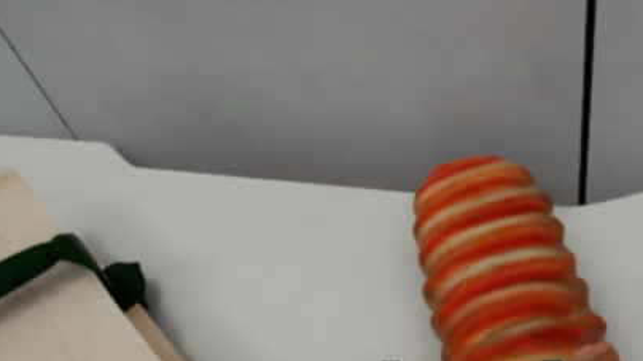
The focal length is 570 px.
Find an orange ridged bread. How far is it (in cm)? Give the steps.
Pixel: (516, 304)
Endpoints: (431, 315), (577, 273)
Size in the image = √((577 − 431)² + (315 − 273)²) = 152 px
Physical size ≈ 6.3 cm
Depth = focal length × physical size ÷ size in the image = 570 × 6.3 ÷ 152 = 23.6 cm
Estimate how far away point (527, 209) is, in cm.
25.6
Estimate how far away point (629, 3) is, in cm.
24.6
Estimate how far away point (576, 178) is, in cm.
32.2
